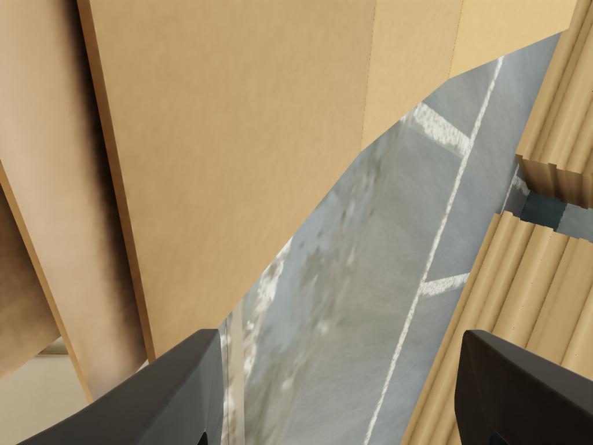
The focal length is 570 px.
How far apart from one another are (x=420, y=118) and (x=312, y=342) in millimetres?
357

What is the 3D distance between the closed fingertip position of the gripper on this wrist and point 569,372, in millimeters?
34

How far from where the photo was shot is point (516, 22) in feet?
0.77

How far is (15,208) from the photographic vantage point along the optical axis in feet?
0.22

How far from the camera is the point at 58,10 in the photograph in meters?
0.06

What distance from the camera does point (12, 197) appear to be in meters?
0.06

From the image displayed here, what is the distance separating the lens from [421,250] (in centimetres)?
107.9

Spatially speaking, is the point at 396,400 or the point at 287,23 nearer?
the point at 287,23

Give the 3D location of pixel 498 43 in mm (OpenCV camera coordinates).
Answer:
(82, -72, 231)

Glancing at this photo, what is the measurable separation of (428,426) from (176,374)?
1610mm

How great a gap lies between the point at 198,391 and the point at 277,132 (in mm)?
61

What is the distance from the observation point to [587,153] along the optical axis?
4.895 feet

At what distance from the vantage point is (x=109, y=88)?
0.07 m

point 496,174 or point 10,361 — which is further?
point 496,174

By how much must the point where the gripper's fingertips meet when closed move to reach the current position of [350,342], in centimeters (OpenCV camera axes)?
(7.9, 16.9, 81.7)

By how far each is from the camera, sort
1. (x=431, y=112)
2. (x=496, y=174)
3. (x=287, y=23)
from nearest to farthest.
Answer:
(x=287, y=23)
(x=431, y=112)
(x=496, y=174)

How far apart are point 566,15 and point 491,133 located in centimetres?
103.6

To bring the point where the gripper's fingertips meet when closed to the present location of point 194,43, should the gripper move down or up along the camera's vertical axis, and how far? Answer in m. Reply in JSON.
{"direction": "up", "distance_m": 0.046}

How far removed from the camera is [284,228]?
0.13 m

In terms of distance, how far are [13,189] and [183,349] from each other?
0.088ft

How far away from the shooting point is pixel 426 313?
1292mm

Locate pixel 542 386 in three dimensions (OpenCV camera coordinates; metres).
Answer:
(0.024, 0.016, 0.056)

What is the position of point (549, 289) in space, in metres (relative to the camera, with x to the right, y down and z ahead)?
(0.666, 0.176, 1.500)

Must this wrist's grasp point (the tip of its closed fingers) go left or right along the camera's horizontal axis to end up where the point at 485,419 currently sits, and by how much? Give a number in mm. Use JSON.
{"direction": "right", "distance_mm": 17}

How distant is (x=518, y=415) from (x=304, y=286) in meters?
0.62

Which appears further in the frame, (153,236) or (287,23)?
(287,23)

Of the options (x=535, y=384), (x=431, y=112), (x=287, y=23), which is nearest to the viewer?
(x=535, y=384)
